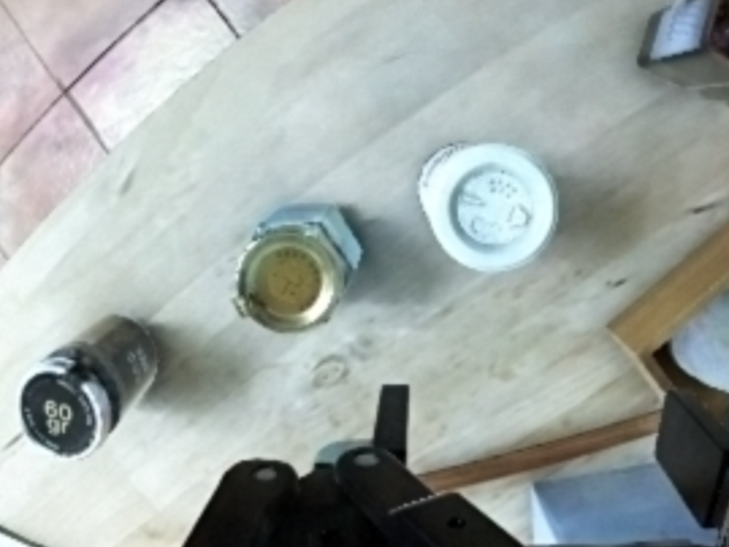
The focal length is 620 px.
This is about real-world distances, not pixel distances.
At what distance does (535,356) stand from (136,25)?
118.1 cm

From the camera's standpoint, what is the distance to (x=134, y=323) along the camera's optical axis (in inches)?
14.13

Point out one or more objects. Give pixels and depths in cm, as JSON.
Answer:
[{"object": "small jar", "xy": [131, 366], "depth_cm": 32.8}]

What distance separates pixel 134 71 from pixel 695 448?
132.2 cm

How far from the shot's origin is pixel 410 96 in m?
0.332

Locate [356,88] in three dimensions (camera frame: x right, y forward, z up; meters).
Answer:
(-0.006, 0.332, 0.102)

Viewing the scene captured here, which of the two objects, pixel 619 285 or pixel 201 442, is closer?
pixel 619 285

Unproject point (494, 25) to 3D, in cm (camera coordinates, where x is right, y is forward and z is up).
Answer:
(6.7, 32.2, 13.8)

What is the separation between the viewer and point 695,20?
25.0 cm

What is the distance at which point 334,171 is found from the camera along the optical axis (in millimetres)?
342

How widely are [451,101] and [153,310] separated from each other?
0.210m

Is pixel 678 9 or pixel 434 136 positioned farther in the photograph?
pixel 434 136

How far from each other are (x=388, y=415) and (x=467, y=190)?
0.121 meters

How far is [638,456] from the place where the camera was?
0.371 m

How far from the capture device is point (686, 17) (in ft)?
0.852

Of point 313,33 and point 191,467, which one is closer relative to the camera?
point 313,33

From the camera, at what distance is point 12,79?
123.2 cm

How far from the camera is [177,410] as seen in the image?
1.234 feet
